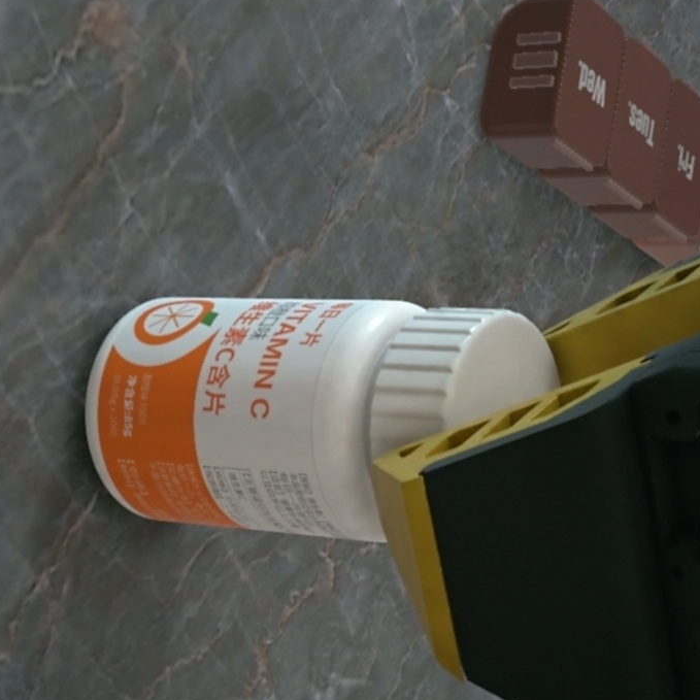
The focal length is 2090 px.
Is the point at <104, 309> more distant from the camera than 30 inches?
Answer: No
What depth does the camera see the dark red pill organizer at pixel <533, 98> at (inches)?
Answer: About 20.1 inches
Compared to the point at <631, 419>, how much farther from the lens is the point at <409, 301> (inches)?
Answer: About 7.8 inches
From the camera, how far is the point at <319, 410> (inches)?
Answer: About 14.2 inches
